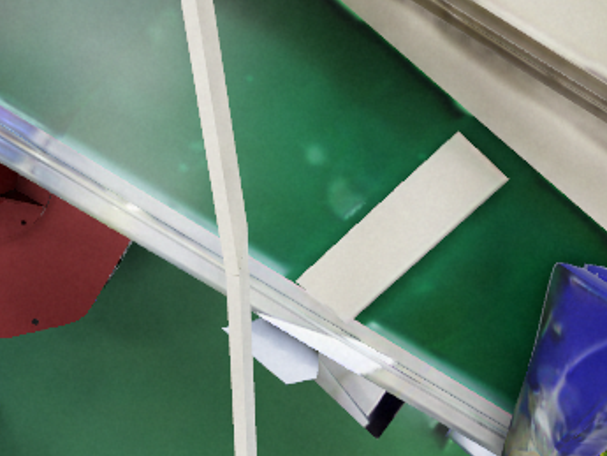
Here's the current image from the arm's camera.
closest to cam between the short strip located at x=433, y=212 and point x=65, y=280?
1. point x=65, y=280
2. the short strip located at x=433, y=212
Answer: 2
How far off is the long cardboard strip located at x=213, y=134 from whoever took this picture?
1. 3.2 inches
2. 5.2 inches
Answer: 2
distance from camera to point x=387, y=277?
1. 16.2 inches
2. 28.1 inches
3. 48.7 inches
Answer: 1
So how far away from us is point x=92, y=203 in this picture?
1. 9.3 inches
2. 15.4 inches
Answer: 2
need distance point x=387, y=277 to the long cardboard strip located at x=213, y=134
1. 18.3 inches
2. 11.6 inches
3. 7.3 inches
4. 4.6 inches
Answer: 2
